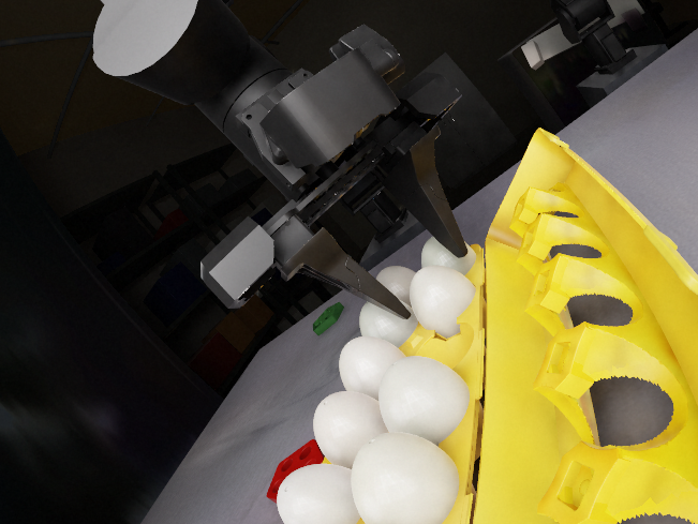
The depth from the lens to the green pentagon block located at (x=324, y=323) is 48 cm.
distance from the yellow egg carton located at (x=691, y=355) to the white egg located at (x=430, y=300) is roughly 15 cm
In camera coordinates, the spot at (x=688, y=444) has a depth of 5 cm.
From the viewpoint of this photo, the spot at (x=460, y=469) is 12 cm away.
